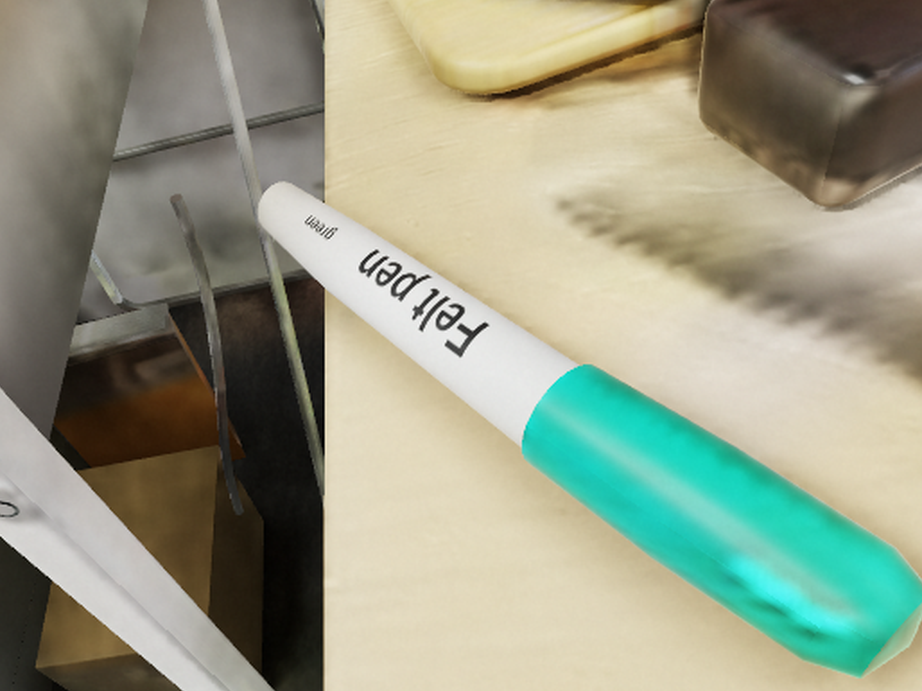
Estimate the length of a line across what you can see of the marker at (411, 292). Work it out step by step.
Physical size ≈ 1.4 cm
Endpoints: (382, 334), (428, 269)
Size in pixels = √((428 − 382)² + (334 − 269)²) = 80 px
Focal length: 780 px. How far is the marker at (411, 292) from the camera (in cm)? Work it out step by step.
Depth = focal length × physical size / size in pixels = 780 × 1.4 / 80 = 13.7 cm
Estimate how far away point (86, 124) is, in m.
0.252
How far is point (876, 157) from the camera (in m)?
0.135
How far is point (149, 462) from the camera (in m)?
1.095
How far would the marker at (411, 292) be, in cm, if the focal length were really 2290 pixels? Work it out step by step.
Depth = focal length × physical size / size in pixels = 2290 × 1.4 / 80 = 40.1 cm
